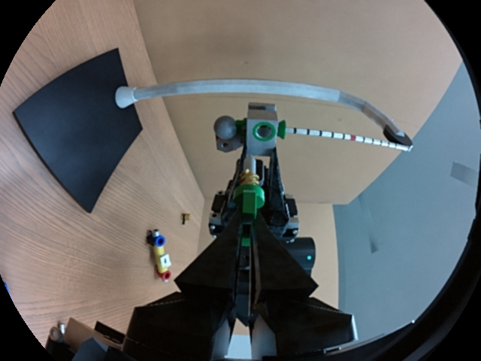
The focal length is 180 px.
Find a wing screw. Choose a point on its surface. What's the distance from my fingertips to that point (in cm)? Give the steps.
Where the fingertips would meet: at (247, 215), depth ≈ 10.0 cm
Wing screw: at (249, 180), depth ≈ 10.5 cm
Ahead = object depth - fingertip depth = 10.5 - 10.0 = 0.5 cm
Right of the fingertips ≈ 0.2 cm
Down from the fingertips ≈ -2.0 cm
Distance = sqrt(ahead^2 + right^2 + down^2) = sqrt(0.5^2 + 0.2^2 + (-2.0)^2) = 2.1 cm
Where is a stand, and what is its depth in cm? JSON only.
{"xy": [83, 118], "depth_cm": 18.3}
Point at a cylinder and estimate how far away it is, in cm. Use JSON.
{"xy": [163, 264], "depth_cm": 41.9}
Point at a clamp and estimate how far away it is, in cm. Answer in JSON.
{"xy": [257, 116], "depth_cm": 14.3}
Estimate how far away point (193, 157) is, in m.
0.711
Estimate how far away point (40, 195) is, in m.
0.123
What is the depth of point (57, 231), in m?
0.149
